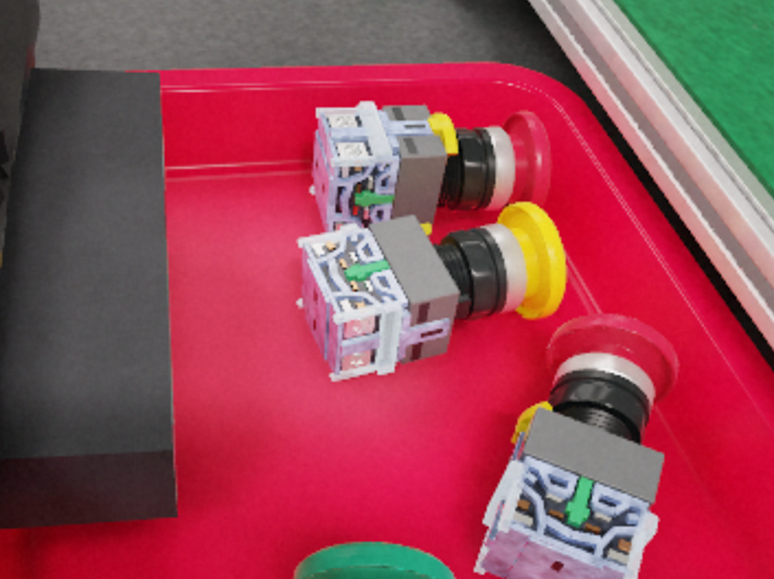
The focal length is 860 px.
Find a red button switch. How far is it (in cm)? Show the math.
Pixel: (573, 485)
Opposite edges: (514, 434), (657, 484)
Apparent size = sqrt((657 - 514)**2 + (484 - 434)**2) = 151 px
Real size ~ 4.1 cm
Depth = focal length * real size / apparent size = 860 * 4.1 / 151 = 23.4 cm
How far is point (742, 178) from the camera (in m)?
0.265
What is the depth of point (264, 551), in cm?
23.1
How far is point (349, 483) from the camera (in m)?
0.248
